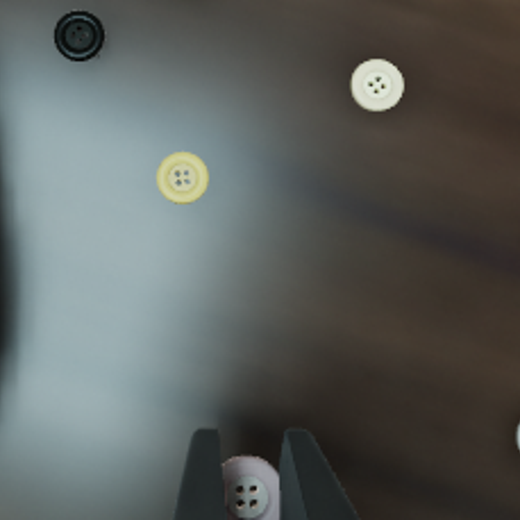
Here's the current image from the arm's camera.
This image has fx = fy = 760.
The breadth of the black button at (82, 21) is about 11 millimetres.
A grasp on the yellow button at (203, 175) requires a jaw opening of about 11 millimetres.
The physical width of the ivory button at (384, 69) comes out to 11 millimetres.
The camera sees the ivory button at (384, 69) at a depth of 162 millimetres.
